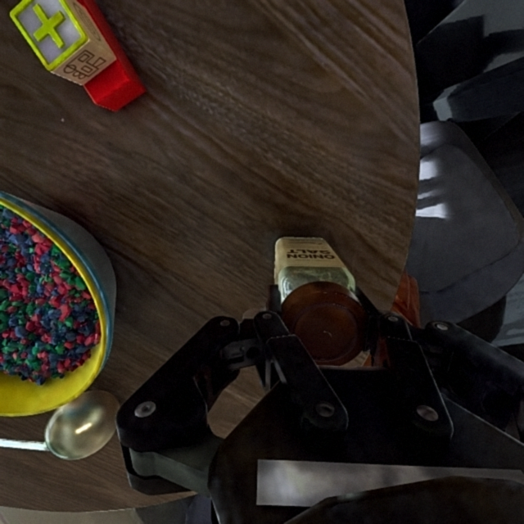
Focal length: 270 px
What tool-frame translation puts the tip on the wooden cube block at (77, 40)? Round it.
left 13 cm, then up 14 cm, then forward 2 cm
Would you need to slide right to line up with the blue bowl at (88, 246)? True or false?
false
how far forward along the gripper's pointing direction is the blue bowl at (88, 246) relative to the finger tips
Round it.
3 cm
